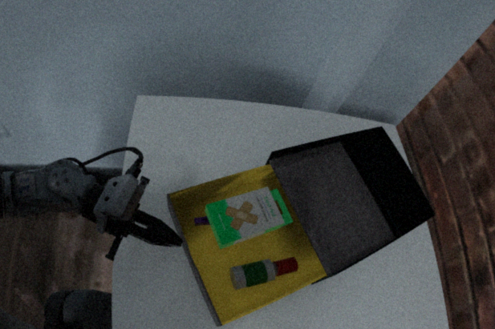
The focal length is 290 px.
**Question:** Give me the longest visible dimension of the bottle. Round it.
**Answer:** 7cm

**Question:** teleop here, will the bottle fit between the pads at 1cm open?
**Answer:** nope

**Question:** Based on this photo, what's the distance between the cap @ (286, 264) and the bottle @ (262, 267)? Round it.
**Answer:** 4cm

